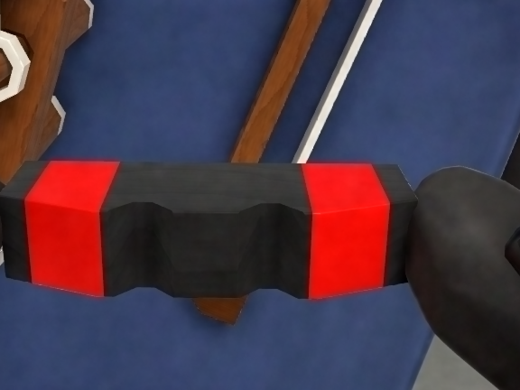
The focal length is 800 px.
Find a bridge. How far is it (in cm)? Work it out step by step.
Position in the image: (119, 212)
Opposite edges: (1, 228), (407, 232)
Size in pixels = √((407 − 1)² + (232 − 228)²) = 406 px
Real size ≈ 5.2 cm
Depth = focal length × real size ÷ size in pixels = 800 × 5.2 ÷ 406 = 10.2 cm
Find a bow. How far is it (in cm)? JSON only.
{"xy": [258, 116], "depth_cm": 26.8}
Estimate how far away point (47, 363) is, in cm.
31.7
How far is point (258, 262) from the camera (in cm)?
10.3
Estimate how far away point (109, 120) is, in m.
0.281
